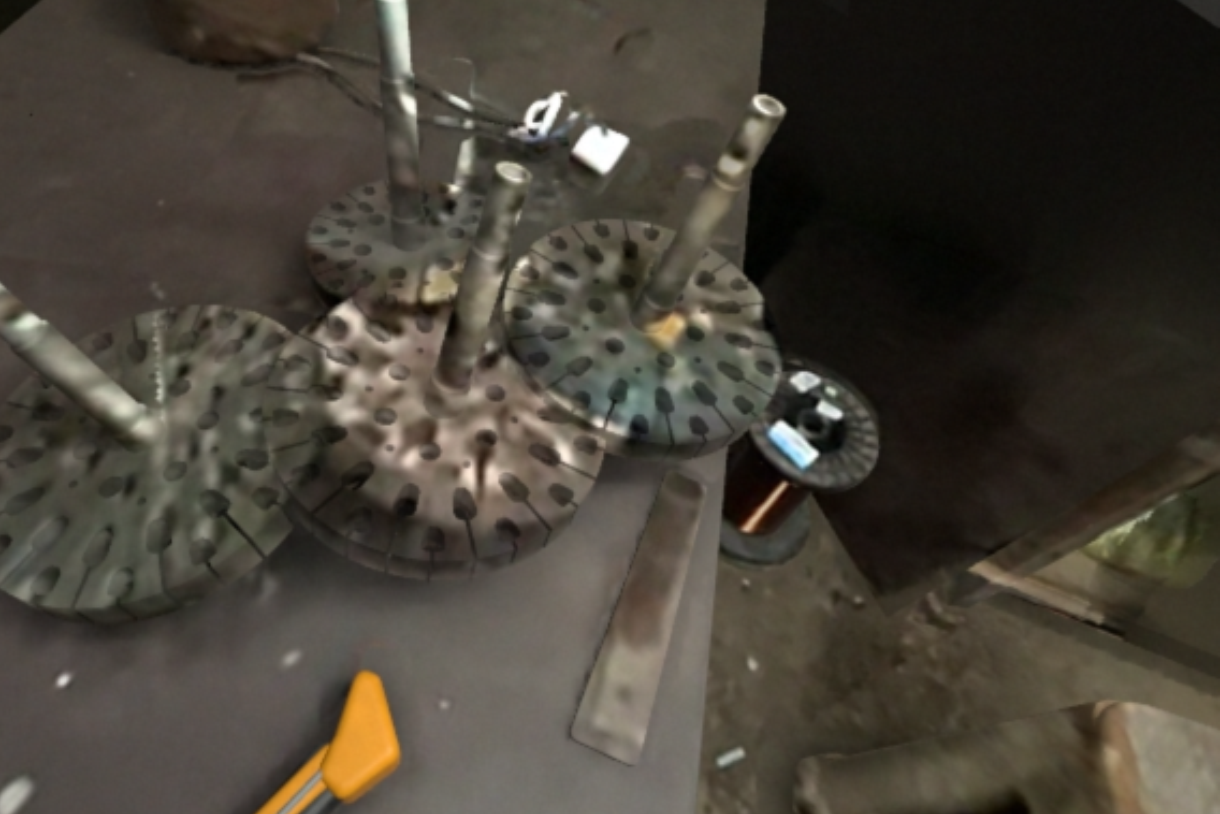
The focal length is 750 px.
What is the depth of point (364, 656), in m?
0.271
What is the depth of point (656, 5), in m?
0.551
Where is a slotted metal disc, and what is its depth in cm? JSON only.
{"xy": [398, 396], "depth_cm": 27.8}
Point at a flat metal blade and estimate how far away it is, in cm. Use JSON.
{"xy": [604, 731], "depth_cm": 26.3}
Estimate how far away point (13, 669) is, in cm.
25.5
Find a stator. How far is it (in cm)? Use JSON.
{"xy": [666, 351], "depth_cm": 30.6}
